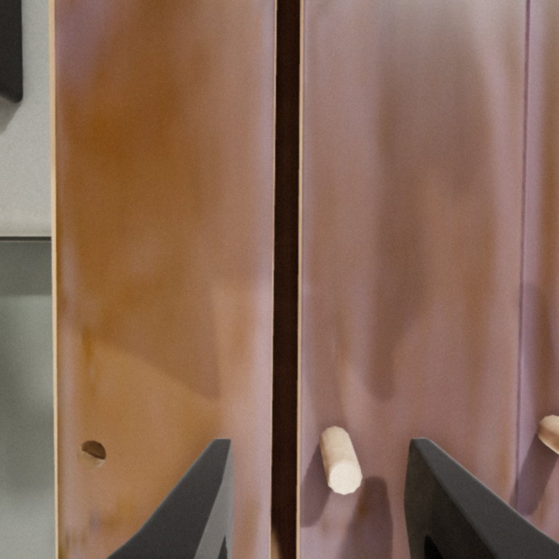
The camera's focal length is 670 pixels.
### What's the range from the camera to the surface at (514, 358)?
Approx. 12.2 cm.

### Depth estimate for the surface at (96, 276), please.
Approx. 12.1 cm.

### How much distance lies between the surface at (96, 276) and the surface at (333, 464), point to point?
Approx. 5.4 cm.

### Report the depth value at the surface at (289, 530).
Approx. 14.7 cm.

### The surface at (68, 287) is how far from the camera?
Approx. 12.1 cm.

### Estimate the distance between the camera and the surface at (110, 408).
Approx. 12.2 cm.

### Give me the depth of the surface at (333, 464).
Approx. 10.4 cm.

